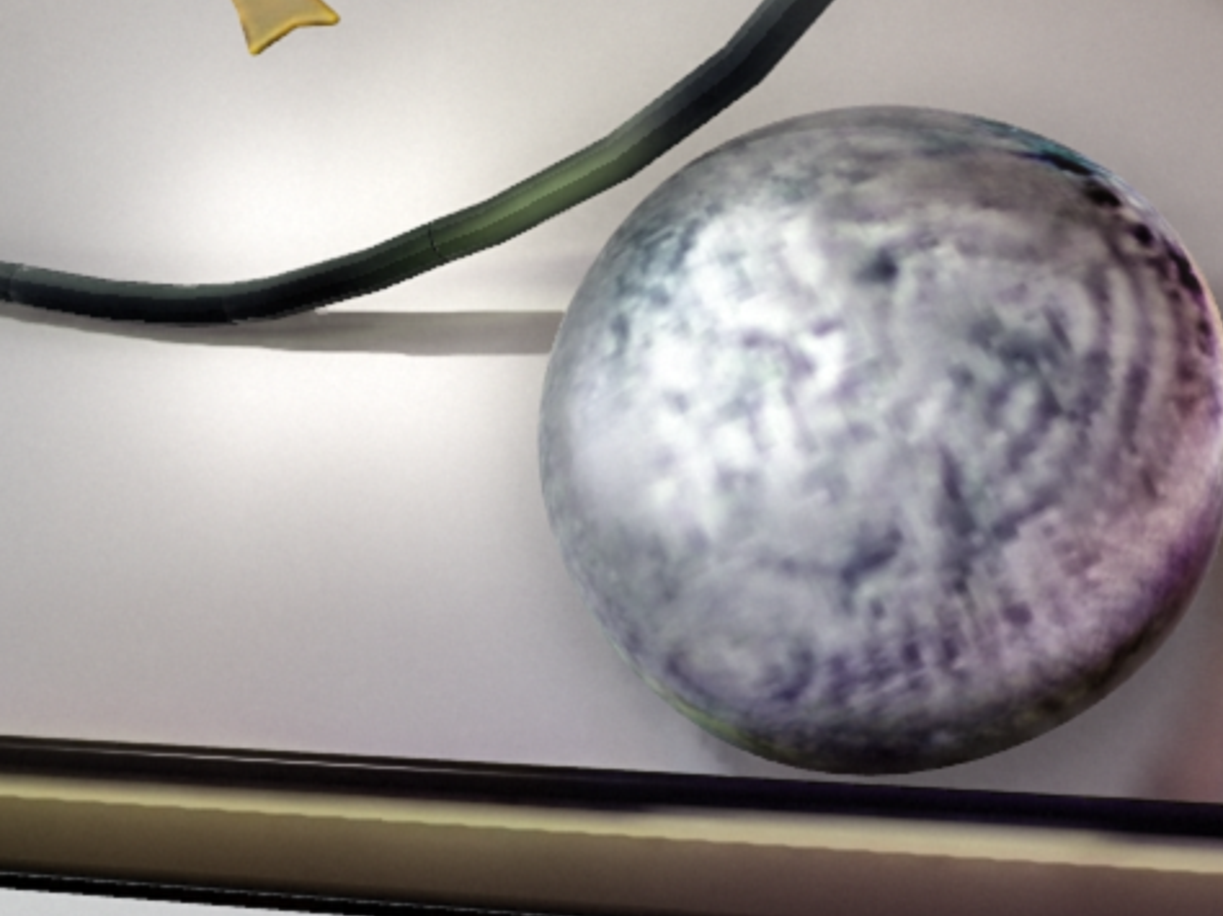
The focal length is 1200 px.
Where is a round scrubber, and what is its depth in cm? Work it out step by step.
Location: (811, 481)
Endpoints: (887, 106), (887, 773)
Apparent size = 773 - 106 = 667 px
Actual size ≈ 7.5 cm
Distance from the camera = focal length · actual size / apparent size = 1200 · 7.5 / 667 = 13.5 cm
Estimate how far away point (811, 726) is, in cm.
11.9
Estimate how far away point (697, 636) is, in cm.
12.3
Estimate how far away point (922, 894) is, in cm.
9.3
